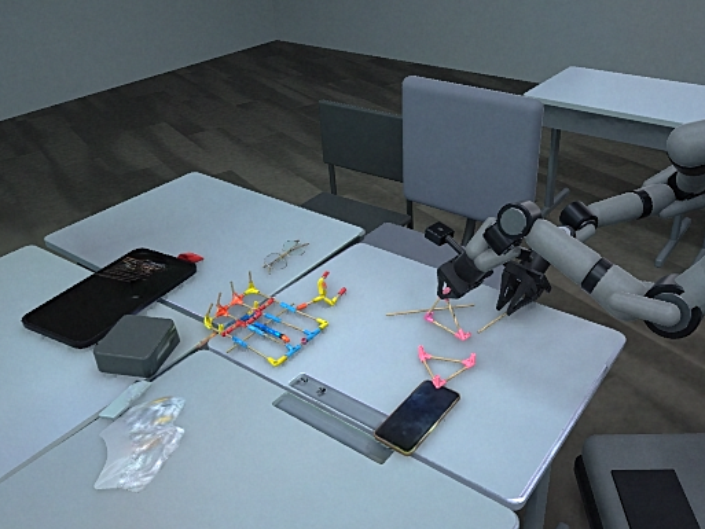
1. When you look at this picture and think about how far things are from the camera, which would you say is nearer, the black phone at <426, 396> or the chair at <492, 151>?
the black phone
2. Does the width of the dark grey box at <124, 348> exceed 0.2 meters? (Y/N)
N
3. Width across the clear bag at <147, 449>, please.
0.13 meters
